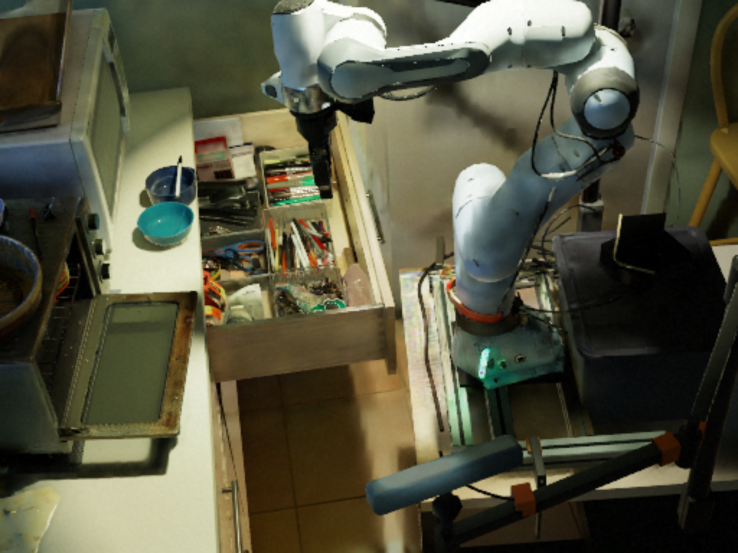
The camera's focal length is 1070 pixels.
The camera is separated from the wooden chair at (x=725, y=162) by 2.81 metres.
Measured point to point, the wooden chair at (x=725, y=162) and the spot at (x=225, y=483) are 1.59 metres apart.
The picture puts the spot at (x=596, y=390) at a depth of 1.94 metres.
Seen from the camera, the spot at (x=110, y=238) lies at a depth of 2.14 metres.
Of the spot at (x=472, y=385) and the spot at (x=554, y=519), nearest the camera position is the spot at (x=472, y=385).
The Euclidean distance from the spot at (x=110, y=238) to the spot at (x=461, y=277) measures 0.72 metres.
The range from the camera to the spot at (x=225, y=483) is 2.05 metres.
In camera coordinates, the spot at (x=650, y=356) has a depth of 1.86 metres.
